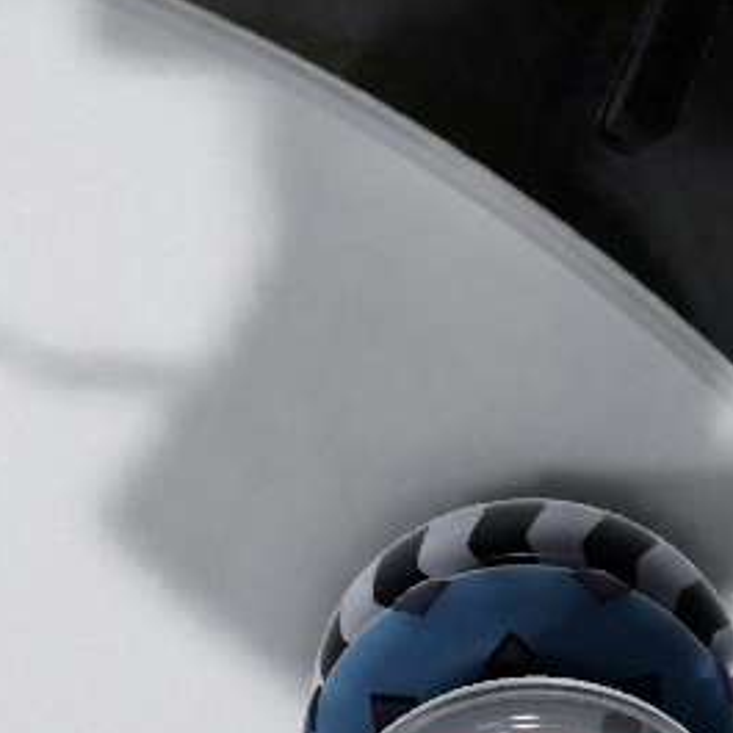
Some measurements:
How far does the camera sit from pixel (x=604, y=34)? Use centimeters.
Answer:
I'd estimate 119.9 cm.
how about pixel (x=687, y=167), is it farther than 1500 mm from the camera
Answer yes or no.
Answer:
no
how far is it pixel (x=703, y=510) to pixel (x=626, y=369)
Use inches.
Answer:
I'd say 1.6 in.
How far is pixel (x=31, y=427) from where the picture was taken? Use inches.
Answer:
Estimated at 10.2 in.
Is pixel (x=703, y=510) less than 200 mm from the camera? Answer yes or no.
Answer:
no
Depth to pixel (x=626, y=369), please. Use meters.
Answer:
Looks like 0.234 m.
